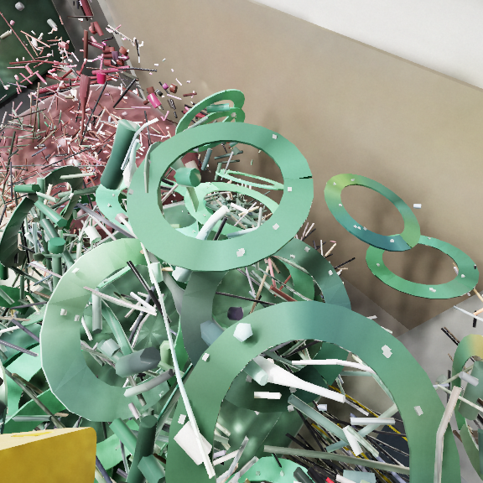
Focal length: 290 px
Can you tell me the distance from the gripper's fingers to the ring at x=285, y=324? Reply in plain English.
From the end effector fingertips to the ring at x=285, y=324 it is 0.029 m.

Does the end effector need a leftward or rightward shift to align with point x=425, y=249? Reply in plain English.
Relative to the end effector, point x=425, y=249 falls on the right.

Starting from the current fingertip position, how should the arm move in the gripper frame to reach point x=126, y=244? Reply in plain English.
Seen from the gripper's frame, the fingertips reach point x=126, y=244 by moving 0.066 m to the left, 0.050 m up and 0.042 m forward.

Give the along-axis distance from the fingertip plane to point x=425, y=249. Reply in plain English.
The axial distance from the jaws to point x=425, y=249 is 0.170 m.

Teleop question: on the wrist feed, do I drive up or down to aim at point x=425, y=249? Reply in plain English.
Pointing the TCP at point x=425, y=249 means moving it in the image up.

